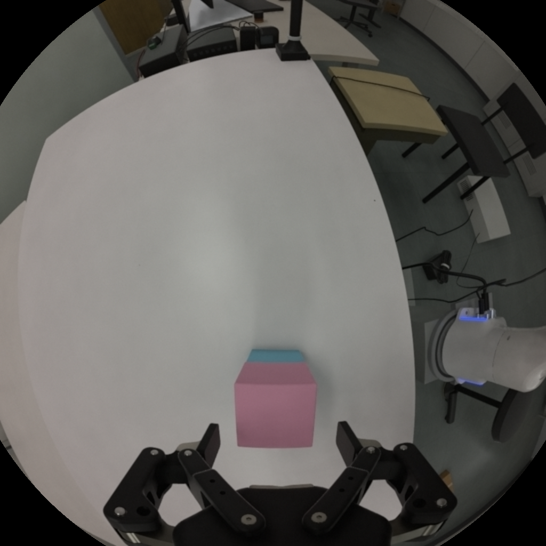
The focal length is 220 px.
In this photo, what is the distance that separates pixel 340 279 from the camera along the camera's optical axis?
27.5 centimetres

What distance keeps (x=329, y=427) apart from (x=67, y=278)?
49.7 cm

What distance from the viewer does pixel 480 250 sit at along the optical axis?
1.053 metres

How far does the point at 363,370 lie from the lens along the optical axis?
26.0 cm

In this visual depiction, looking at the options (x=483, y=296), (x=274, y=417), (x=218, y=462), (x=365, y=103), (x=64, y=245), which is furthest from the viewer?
(x=365, y=103)

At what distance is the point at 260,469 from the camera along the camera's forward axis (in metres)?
0.240

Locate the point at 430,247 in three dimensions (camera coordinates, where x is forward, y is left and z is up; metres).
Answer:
(1.055, -0.916, 0.148)

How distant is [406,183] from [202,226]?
1321 millimetres

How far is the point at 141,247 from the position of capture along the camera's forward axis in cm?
28.3

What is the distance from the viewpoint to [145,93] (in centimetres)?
33.0

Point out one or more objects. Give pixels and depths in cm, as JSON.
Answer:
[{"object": "pink cube", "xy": [290, 422], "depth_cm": 14.0}, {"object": "chair seat", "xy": [478, 137], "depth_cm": 63.9}]

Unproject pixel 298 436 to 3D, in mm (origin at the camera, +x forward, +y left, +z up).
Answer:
(138, -20, -128)

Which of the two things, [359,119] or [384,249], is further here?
[359,119]

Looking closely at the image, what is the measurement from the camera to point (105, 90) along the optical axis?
537mm

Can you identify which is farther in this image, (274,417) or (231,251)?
(231,251)

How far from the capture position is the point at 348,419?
25.1 centimetres

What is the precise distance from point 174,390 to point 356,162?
43.4cm

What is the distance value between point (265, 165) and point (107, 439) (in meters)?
0.553
